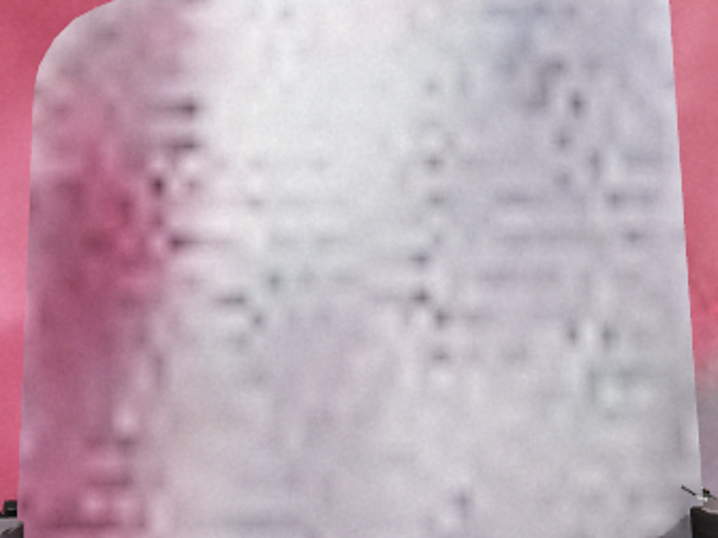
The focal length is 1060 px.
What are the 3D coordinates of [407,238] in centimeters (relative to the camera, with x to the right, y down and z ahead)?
(0.3, -0.2, 6.7)

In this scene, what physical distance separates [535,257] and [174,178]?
0.023 metres

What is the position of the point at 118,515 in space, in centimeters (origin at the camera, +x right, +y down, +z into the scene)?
(-1.4, 1.5, 6.2)

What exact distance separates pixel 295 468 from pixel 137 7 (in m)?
0.031

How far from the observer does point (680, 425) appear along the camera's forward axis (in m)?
0.067

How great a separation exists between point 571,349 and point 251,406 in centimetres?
2.0

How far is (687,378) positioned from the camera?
67 mm

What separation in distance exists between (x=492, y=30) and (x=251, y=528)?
1.37 inches

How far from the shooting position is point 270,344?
0.065 meters

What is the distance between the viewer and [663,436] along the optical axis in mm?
66

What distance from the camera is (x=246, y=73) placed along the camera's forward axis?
0.068m

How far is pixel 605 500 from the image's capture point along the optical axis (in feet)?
0.215

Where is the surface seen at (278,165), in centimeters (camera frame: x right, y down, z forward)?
(-0.5, -0.6, 6.7)

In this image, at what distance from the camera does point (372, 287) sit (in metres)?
0.066

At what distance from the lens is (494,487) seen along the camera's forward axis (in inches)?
2.55

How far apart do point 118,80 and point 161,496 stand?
2.6cm

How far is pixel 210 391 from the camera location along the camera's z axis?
64 mm
